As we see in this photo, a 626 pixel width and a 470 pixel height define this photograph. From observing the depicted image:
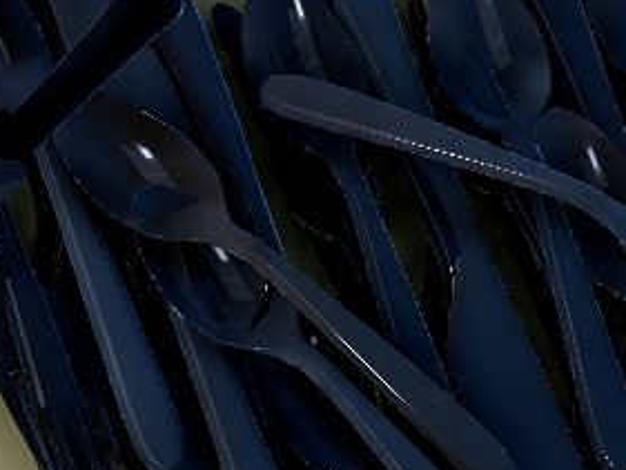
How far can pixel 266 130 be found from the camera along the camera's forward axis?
53.69 inches

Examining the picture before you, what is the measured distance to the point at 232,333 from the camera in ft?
4.34

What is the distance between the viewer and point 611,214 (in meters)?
1.34

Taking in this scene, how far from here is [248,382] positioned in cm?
132.0

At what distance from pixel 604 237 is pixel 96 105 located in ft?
0.40

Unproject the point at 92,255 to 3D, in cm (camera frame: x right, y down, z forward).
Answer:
(-5.0, 0.5, 133.0)

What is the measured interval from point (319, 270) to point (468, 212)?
0.123 feet

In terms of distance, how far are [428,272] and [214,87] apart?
66 millimetres

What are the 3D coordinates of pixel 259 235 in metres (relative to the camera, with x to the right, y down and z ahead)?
(-0.012, 0.000, 1.329)

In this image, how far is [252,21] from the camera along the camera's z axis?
1.37 metres

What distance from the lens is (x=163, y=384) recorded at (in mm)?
1320

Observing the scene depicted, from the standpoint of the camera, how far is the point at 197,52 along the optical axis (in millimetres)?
1357

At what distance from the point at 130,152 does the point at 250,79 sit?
1.51 inches

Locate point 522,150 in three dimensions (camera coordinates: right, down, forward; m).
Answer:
(0.048, -0.020, 1.348)

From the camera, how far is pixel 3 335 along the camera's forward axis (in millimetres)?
1326

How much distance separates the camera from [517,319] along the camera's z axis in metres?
1.34
